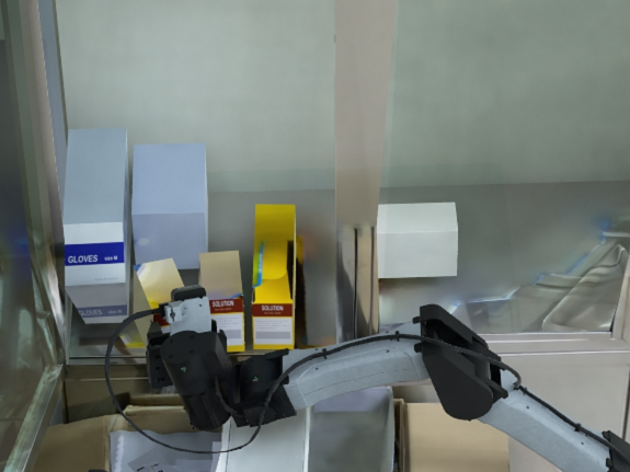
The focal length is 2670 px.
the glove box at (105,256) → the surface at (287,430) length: 0.36 m
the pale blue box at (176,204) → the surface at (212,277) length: 0.15 m
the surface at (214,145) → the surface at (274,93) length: 0.13 m
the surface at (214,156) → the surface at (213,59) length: 0.17 m
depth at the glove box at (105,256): 3.58 m
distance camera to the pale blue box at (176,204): 3.62 m
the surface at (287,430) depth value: 3.45 m
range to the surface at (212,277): 3.53 m
